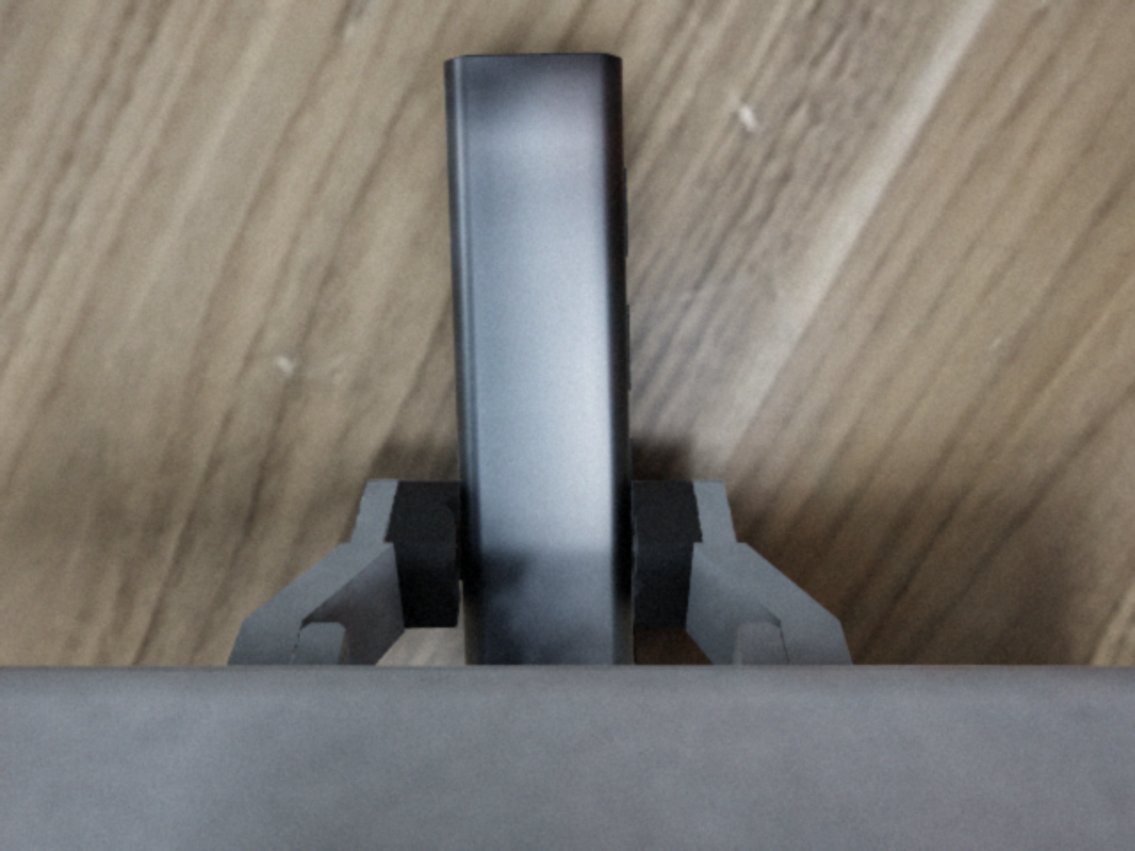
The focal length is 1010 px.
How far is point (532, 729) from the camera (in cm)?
10.8
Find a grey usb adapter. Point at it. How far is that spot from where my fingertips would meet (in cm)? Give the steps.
Where the fingertips would meet: at (546, 506), depth ~ 16.7 cm
Grey usb adapter: at (536, 538), depth ~ 15.9 cm
Forward = object depth - fingertip depth = 15.9 - 16.7 = -0.8 cm
Right of the fingertips ~ -0.1 cm
Down from the fingertips ~ 0.4 cm
Total distance = sqrt(forward**2 + right**2 + down**2) = sqrt((-0.8)**2 + (-0.1)**2 + 0.4**2) = 0.9 cm
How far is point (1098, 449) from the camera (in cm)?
18.6
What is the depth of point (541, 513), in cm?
15.9
